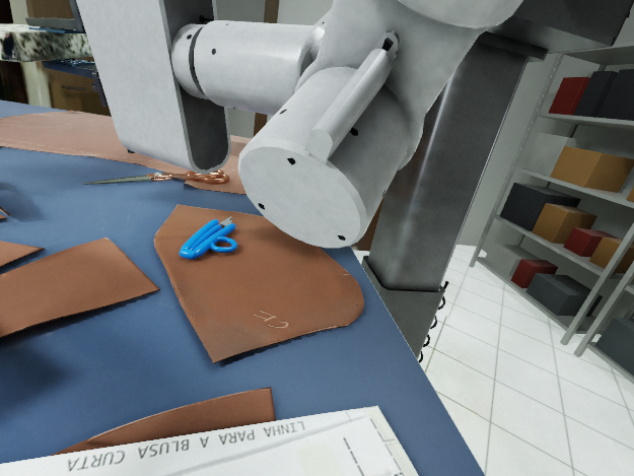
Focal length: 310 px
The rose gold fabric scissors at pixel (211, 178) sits fifty-nine centimetres from the camera.
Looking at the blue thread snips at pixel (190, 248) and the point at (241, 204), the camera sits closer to the blue thread snips at pixel (190, 248).
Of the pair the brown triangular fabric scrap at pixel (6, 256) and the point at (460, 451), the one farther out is the brown triangular fabric scrap at pixel (6, 256).
